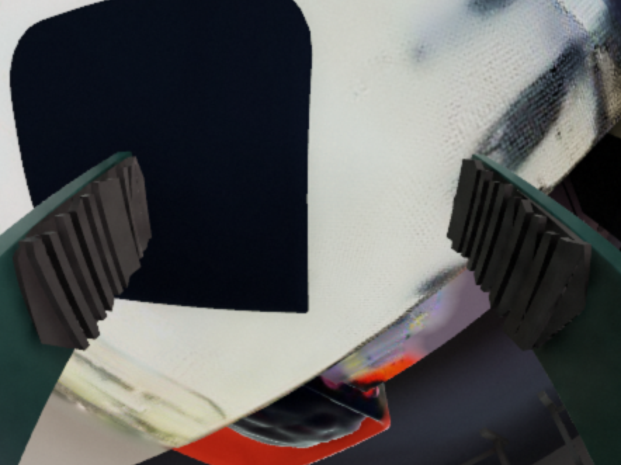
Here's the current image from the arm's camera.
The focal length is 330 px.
real distance the point at <481, 89> to the point at <506, 246> (centimetres): 7.8
the point at <197, 236> observed depth (centimetres): 13.0
lens-to-point at <367, 329> distance (centimetres): 16.1
the point at <506, 246> depth (from camera) (centimetres): 5.9
the point at <484, 389> compared to the point at <503, 336>, nearer: point at <503, 336>
